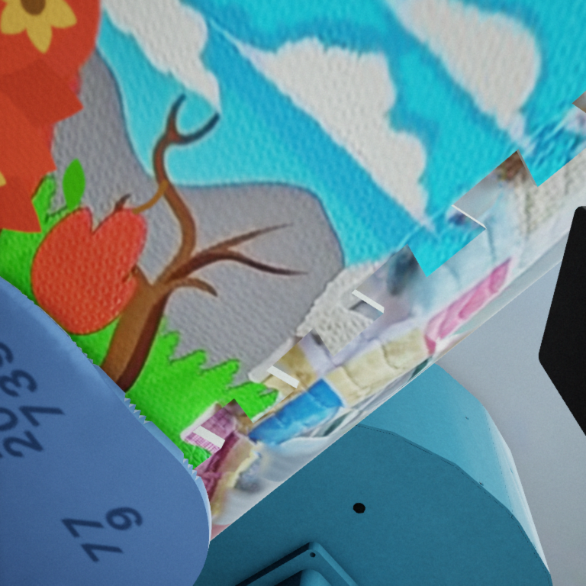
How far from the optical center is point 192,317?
320 mm

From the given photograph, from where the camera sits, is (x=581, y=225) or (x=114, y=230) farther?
(x=114, y=230)

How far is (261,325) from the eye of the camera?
0.318 m

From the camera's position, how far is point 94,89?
0.285 metres

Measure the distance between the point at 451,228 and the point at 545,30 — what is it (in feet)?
0.301

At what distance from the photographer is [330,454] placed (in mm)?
613

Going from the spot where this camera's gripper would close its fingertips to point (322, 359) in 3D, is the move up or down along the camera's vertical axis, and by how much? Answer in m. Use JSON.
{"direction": "down", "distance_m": 0.039}

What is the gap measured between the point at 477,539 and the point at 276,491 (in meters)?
0.214

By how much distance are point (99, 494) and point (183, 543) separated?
0.196 ft

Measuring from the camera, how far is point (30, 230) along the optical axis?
1.039 ft

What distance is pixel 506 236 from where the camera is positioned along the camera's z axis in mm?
302

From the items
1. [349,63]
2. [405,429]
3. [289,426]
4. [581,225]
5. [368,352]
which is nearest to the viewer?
[581,225]

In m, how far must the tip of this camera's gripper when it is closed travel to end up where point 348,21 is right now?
0.219

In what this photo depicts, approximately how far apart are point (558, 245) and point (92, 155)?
24.1 centimetres

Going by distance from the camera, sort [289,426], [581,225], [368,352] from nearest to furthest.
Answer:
1. [581,225]
2. [368,352]
3. [289,426]

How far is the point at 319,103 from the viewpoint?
10.76 inches

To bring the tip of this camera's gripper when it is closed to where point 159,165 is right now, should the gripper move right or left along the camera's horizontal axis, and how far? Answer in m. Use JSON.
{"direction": "left", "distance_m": 0.063}

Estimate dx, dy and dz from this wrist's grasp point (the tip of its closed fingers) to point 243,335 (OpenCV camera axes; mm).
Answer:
(-24, 24, 246)

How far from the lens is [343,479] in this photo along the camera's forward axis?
62.0 cm

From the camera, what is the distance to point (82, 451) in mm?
355

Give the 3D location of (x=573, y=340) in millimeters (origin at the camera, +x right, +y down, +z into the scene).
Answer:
(33, 6, 71)

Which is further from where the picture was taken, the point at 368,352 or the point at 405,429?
the point at 405,429

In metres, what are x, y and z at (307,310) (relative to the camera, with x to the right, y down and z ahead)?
(0.007, 0.009, 0.312)

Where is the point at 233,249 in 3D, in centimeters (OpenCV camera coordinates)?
(-3.0, -2.2, 30.4)

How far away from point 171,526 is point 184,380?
0.097 metres

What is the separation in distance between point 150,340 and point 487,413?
23.62 inches

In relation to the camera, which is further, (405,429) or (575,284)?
(405,429)
